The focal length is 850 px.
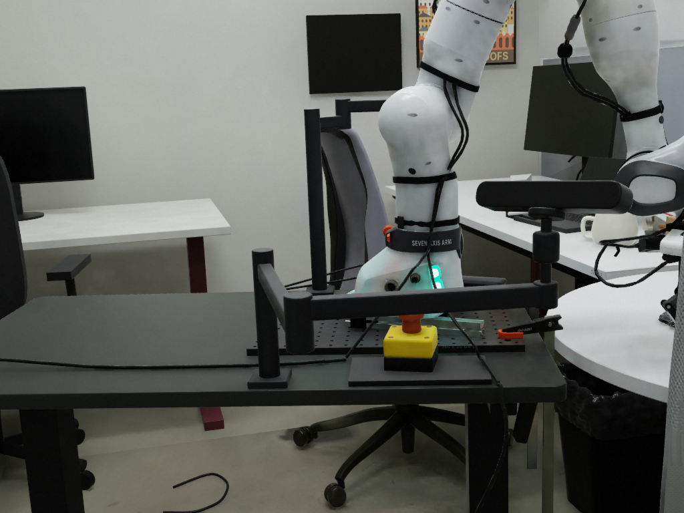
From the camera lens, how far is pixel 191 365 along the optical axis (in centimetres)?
136.4

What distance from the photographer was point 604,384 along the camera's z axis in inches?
97.40

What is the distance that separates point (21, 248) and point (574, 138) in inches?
78.08

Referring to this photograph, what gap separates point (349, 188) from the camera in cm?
244.1

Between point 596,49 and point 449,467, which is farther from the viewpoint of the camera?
point 449,467

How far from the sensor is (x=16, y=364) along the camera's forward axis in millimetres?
1423

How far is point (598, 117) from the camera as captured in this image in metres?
3.036

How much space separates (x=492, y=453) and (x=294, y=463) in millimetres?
1338

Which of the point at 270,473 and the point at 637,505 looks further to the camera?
the point at 270,473

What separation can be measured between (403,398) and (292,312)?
0.399 m

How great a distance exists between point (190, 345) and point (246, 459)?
1413mm

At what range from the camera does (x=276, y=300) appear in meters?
1.034

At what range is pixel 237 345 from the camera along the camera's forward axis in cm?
148.1

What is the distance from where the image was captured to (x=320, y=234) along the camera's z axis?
1766mm

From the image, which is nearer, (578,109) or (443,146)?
(443,146)

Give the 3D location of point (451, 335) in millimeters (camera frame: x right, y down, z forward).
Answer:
(185, 134, 1445)

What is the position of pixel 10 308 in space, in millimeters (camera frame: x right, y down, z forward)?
(-924, 144, 2380)
